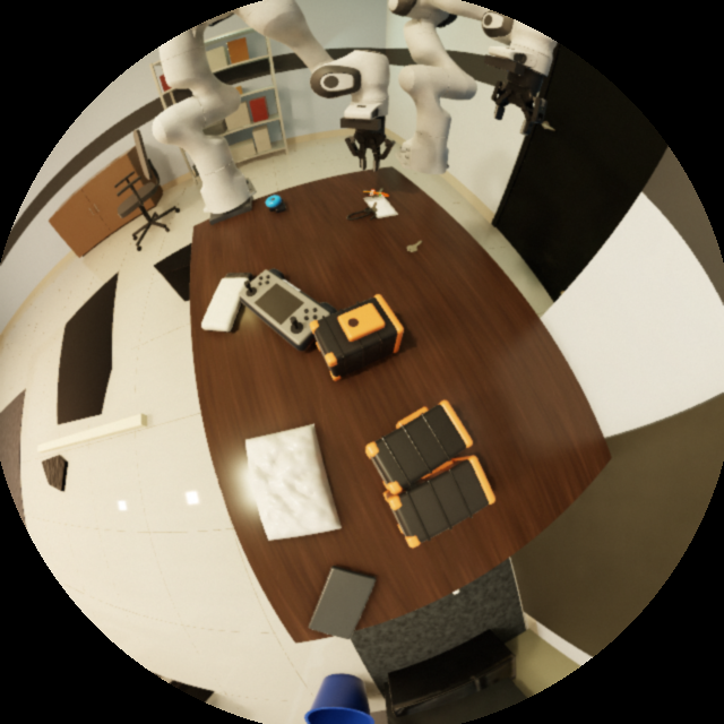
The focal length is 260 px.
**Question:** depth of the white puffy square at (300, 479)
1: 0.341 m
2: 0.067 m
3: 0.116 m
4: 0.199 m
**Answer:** 1

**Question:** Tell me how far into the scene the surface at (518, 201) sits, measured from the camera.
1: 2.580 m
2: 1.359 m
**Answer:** 2

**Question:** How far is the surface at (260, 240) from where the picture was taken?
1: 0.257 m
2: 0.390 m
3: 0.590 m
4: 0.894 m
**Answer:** 3

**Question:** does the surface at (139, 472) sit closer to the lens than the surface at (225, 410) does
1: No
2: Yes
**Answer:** 1

